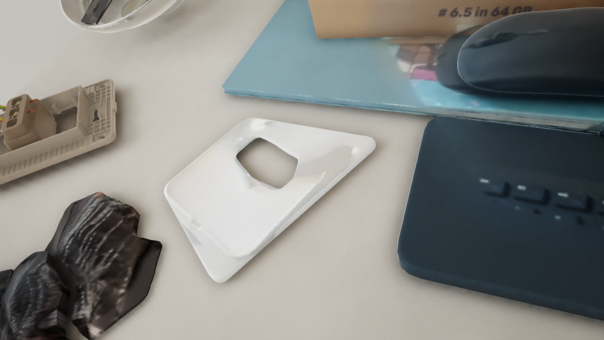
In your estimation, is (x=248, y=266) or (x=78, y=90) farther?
(x=78, y=90)

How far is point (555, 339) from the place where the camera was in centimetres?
18.1

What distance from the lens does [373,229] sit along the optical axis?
0.762 ft

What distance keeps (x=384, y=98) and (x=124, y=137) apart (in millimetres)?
179

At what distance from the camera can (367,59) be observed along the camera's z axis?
1.007 feet

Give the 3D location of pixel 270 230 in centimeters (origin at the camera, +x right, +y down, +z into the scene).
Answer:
(-1.6, 3.0, 23.9)

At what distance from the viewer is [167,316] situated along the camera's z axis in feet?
0.74

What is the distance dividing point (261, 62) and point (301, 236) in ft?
0.48

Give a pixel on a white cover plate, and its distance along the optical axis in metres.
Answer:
[208, 211], 0.256 metres

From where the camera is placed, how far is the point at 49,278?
243 mm

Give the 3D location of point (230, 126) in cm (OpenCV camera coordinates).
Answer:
(-4.6, -2.9, 30.9)

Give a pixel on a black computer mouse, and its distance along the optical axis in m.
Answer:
(574, 63), 0.227 m

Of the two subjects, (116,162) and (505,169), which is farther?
(116,162)

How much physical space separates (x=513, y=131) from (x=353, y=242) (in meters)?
0.10

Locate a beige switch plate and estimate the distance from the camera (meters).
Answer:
[28, 118], 0.320 meters

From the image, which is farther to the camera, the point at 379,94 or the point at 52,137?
the point at 52,137

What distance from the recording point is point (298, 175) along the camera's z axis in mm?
259

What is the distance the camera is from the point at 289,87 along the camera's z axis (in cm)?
30.7

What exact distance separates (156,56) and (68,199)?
147 millimetres

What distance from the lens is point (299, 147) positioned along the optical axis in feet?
0.90
